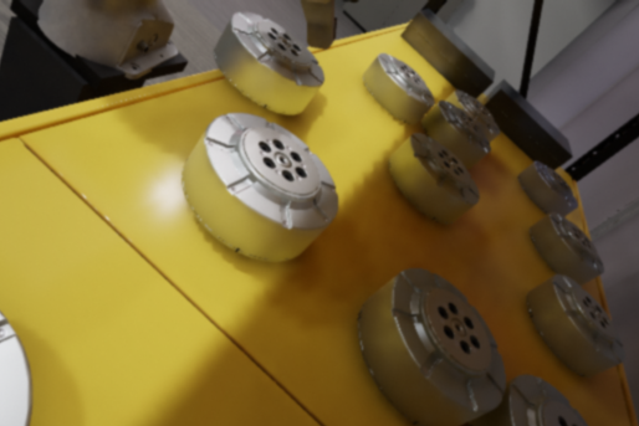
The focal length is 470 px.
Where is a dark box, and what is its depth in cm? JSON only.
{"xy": [556, 145], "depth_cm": 84.1}
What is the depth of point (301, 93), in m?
0.384
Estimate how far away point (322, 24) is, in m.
0.319
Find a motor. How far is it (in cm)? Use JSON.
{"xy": [284, 75], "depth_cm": 36.6}
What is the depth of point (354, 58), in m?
0.613
